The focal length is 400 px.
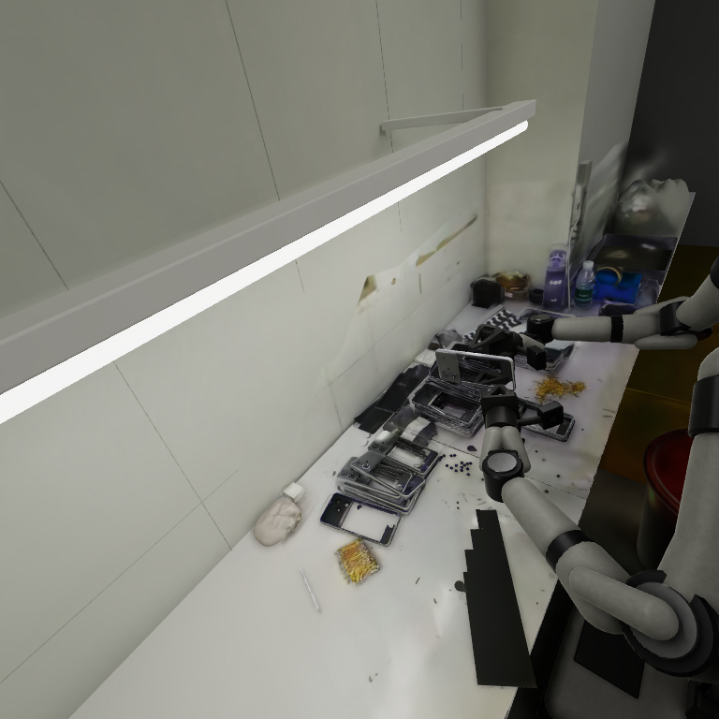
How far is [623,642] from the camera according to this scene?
43.60 inches

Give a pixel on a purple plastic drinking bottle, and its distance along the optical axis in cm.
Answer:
(557, 294), 146.6 cm

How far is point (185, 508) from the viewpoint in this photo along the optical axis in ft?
2.605

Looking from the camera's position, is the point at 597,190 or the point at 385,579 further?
the point at 597,190

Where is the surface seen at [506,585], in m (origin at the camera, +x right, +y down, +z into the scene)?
(0.275, 0.424, 0.759)

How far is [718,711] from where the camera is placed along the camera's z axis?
2.997 ft

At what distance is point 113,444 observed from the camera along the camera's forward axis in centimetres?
65.4

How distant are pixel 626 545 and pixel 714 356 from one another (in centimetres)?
140.9

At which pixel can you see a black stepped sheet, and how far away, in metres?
(496, 650), 0.679 metres

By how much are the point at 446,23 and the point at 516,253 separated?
79.7 centimetres

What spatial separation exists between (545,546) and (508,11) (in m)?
1.463

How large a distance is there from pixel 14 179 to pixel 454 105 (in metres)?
1.150

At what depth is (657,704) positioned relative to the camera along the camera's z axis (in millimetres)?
1002

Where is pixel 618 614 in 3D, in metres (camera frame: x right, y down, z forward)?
(0.258, 0.255, 0.404)

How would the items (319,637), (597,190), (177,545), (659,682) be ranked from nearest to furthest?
(319,637)
(177,545)
(659,682)
(597,190)

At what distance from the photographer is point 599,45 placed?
1189mm

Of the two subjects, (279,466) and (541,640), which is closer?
(279,466)

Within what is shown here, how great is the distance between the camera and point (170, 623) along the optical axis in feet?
2.649

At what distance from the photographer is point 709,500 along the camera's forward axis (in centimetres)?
39.1
